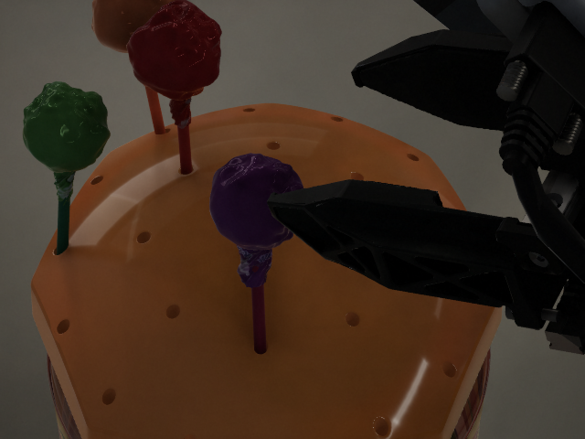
Operator: Distance from camera to the purple lollipop @ (236, 206): does it exceed 20cm?
Robot: yes
Operator: Report the depth value at the red lollipop @ (176, 47). In centimeters, please. Round it.
Robot: 61cm
Operator: How far does the red lollipop @ (176, 47) sit from the green lollipop @ (62, 134), in centimeters? Round it.
Robot: 4cm
Operator: Would you say the green lollipop @ (62, 134) sits under 80cm away from the camera?
Robot: yes
Operator: From this vantage point, how far off is the spot at (475, 132), in centimeters? Round it.
Robot: 96cm
Operator: Camera-to-spot at (62, 124) range, in centimeters? Round it.
Robot: 61cm
Operator: Give me the difference in range between the spot at (303, 330) and the spot at (291, 221), the first being farther. In centimeters, please. Round it.
Robot: 10cm
Operator: How far is the spot at (344, 38) from where the picture was taken, in centimeters? Round it.
Robot: 99cm
